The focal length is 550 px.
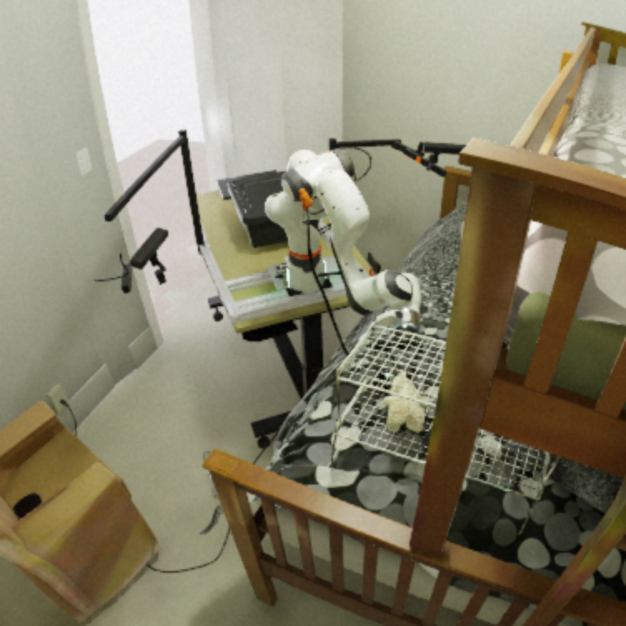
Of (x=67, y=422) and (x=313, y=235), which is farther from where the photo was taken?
(x=67, y=422)

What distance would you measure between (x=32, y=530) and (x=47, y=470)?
1.487ft

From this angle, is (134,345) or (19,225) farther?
(134,345)

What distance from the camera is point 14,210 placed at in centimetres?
206.8

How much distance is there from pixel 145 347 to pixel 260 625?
68.28 inches

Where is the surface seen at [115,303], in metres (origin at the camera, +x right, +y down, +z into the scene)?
(-1.034, -0.072, 2.749)

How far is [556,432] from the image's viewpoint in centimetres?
74.7

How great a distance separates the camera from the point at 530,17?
2207 mm

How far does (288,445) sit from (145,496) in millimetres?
1094

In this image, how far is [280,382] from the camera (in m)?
2.86

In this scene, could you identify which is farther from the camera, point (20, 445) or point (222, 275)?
point (222, 275)

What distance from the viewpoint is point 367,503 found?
54.01 inches

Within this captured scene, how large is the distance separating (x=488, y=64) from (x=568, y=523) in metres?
2.17

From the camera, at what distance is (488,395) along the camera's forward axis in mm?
776

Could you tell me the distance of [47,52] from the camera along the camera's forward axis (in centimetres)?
192.7

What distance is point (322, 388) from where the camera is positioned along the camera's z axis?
1.84 metres

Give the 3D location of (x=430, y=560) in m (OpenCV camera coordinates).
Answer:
(0.258, 0.547, 1.102)

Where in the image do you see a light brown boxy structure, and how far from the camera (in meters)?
(102,535), 1.729 meters
